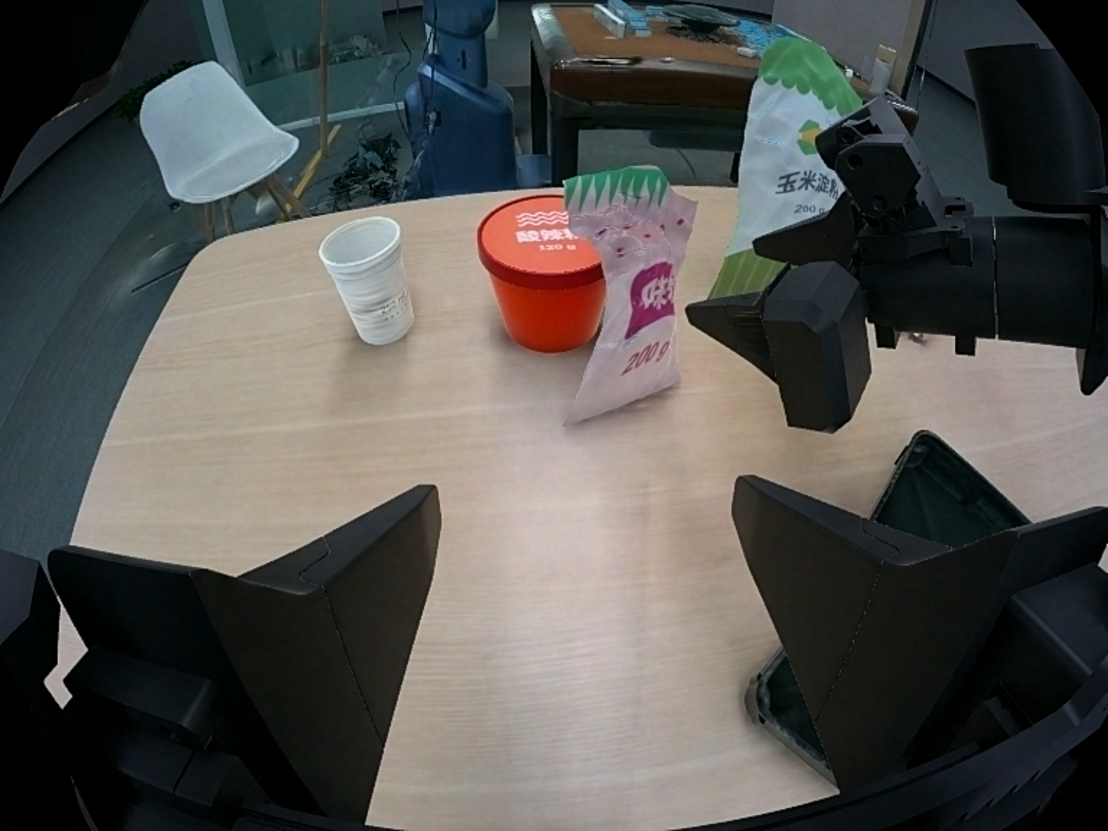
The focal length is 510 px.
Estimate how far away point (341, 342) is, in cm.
45.8
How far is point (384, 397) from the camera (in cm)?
41.9
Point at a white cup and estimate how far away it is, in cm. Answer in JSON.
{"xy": [375, 302], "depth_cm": 41.1}
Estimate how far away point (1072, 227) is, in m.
0.118
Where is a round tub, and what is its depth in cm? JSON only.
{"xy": [550, 319], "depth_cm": 40.3}
